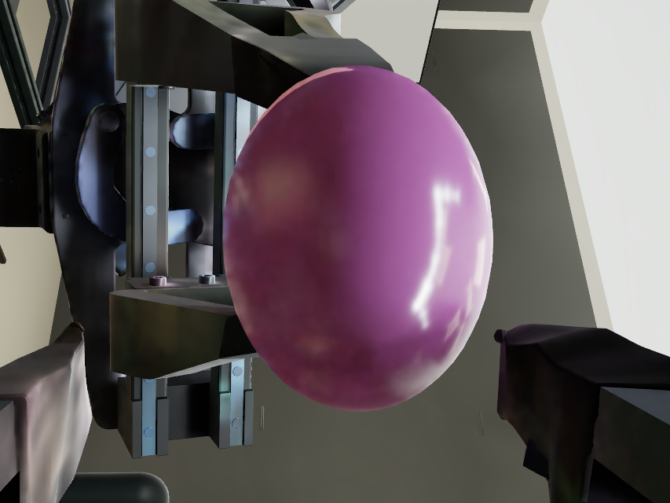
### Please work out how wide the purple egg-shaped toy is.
around 3.8 centimeters

